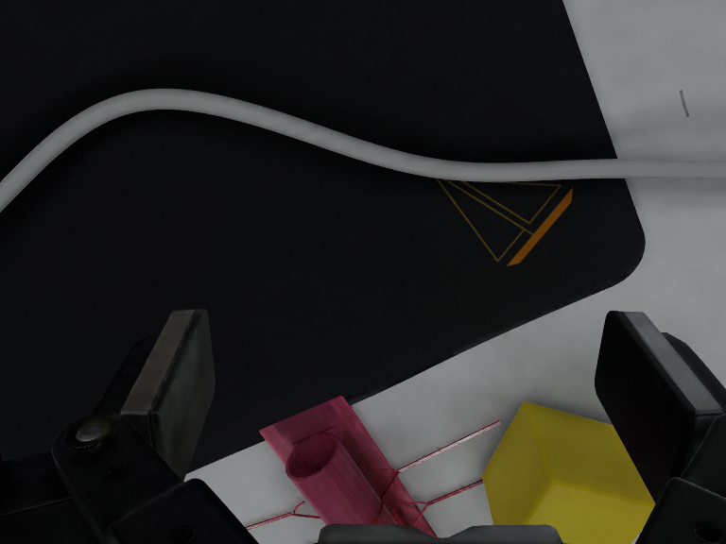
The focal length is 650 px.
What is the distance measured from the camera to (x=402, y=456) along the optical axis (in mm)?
316

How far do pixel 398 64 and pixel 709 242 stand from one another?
0.482 ft

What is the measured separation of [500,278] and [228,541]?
21.0cm

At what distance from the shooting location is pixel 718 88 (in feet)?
0.775

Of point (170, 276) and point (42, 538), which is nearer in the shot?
point (42, 538)

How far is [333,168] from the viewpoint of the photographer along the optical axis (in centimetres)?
24.6

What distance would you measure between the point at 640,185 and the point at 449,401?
0.125 m

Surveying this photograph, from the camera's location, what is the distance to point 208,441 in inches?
12.09

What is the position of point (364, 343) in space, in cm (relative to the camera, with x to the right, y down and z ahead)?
(0.1, 3.1, 28.3)

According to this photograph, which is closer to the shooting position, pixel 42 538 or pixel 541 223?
pixel 42 538

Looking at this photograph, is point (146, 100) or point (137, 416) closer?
point (137, 416)

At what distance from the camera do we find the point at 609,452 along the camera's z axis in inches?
11.26

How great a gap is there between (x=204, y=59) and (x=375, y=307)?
0.118 metres

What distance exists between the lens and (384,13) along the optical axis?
220 mm

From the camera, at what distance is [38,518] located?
93 mm

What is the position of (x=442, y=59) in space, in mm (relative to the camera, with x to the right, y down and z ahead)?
(28, -74, 228)

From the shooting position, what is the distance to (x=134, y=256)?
0.261m

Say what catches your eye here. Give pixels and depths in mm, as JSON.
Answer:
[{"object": "pink tube", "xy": [354, 477], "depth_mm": 294}]
